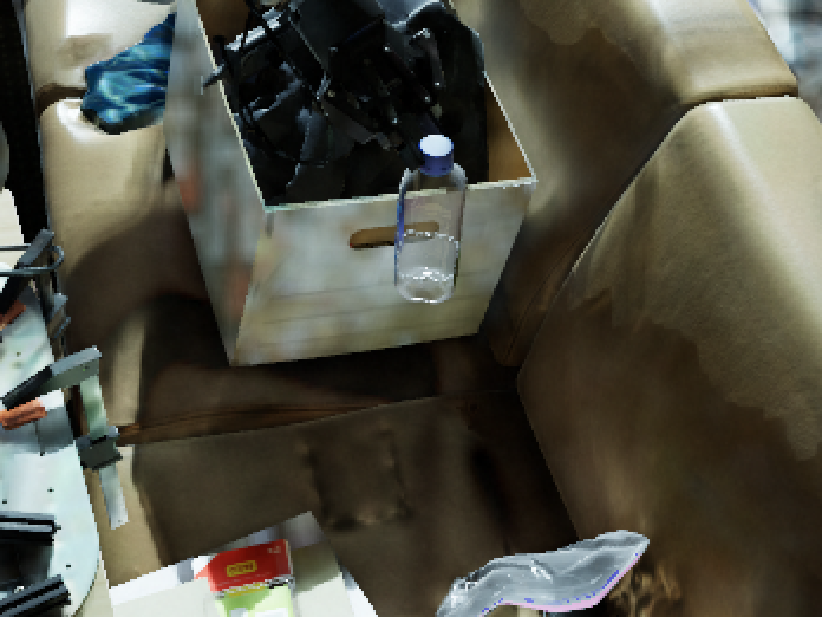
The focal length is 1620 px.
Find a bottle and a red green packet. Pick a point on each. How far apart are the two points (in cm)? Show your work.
Bottle: pixel (438, 273), depth ≈ 149.6 cm
Red green packet: pixel (270, 599), depth ≈ 158.7 cm
Difference in the image plane ≈ 35.7 cm
Depth difference = 158.7 − 149.6 = 9.1 cm
Total distance = √(difference in the image plane² + depth difference²) = √(35.7² + 9.1²) = 36.8 cm
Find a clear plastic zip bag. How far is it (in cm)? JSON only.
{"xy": [601, 566], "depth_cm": 154.0}
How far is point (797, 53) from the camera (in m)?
1.841
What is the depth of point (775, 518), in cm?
140.2
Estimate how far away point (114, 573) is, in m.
1.687
